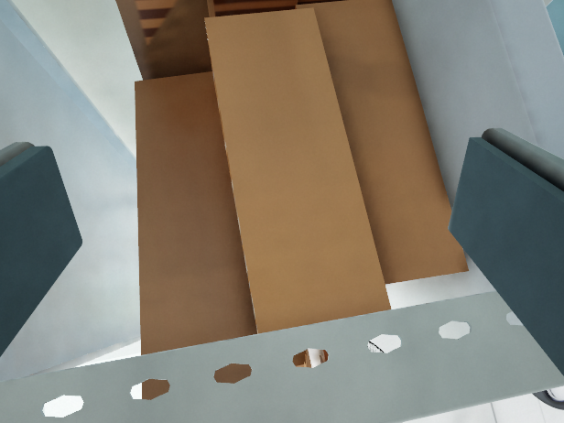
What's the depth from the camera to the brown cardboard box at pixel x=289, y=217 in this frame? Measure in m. 0.187 m
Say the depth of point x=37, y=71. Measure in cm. 49.7 cm
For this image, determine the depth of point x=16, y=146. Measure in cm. 6.5 cm
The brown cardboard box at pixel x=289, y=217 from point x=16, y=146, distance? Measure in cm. 13.3 cm
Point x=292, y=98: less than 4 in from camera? no
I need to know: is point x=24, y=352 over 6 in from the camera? yes
